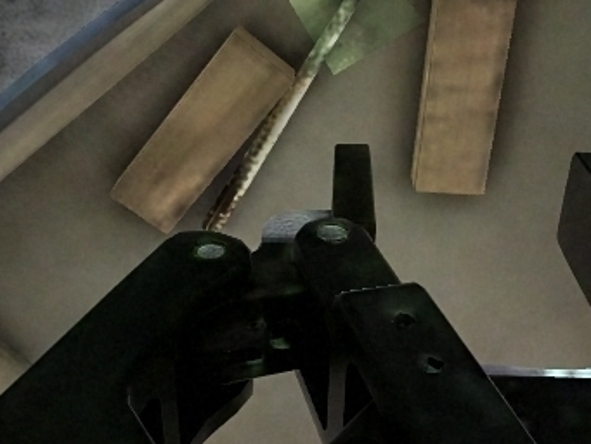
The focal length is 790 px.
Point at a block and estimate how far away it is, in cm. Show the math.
Pixel: (212, 106)
Endpoints: (137, 214), (269, 48)
Size in the image = √((269 − 137)² + (214 − 48)²) = 212 px
Actual size ≈ 7.7 cm
Depth = focal length × actual size ÷ size in the image = 790 × 7.7 ÷ 212 = 28.7 cm
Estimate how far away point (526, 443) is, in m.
0.08
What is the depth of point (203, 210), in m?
0.30
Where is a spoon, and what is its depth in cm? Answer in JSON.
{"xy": [227, 198], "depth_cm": 29.7}
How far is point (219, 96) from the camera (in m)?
0.27
